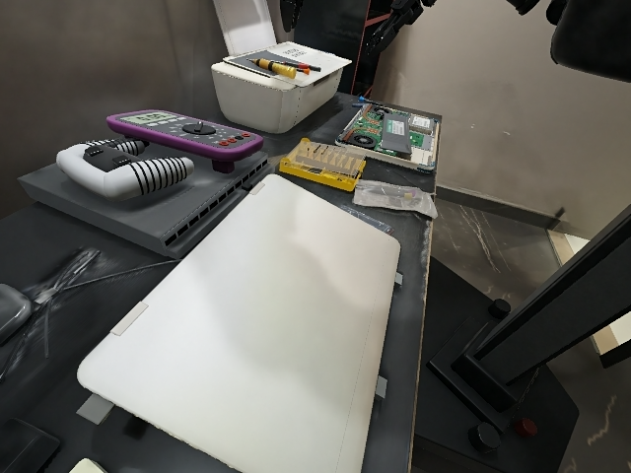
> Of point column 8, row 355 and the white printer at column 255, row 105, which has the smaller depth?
point column 8, row 355
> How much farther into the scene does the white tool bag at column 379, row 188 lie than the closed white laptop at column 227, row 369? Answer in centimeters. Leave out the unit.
29.8
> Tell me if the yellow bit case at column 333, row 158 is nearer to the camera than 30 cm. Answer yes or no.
no
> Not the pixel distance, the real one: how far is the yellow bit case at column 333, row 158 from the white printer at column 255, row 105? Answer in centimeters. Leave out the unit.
23.8
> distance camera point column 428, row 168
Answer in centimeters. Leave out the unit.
61.5
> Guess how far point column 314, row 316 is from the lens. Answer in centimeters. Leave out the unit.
29.6
